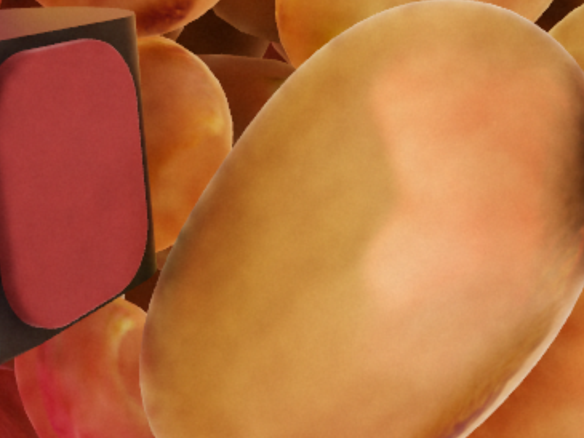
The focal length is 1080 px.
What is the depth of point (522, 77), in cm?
14.9
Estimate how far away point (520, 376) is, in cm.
16.0
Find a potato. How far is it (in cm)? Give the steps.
Location: (300, 285)
Edge pixels: (227, 156), (529, 372)
Span in the image = √((529 - 227)² + (372 - 156)²) = 371 px
True span ≈ 5.3 cm
Distance = focal length · true span / span in the image = 1080 · 5.3 / 371 = 15.4 cm
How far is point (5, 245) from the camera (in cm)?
12.6
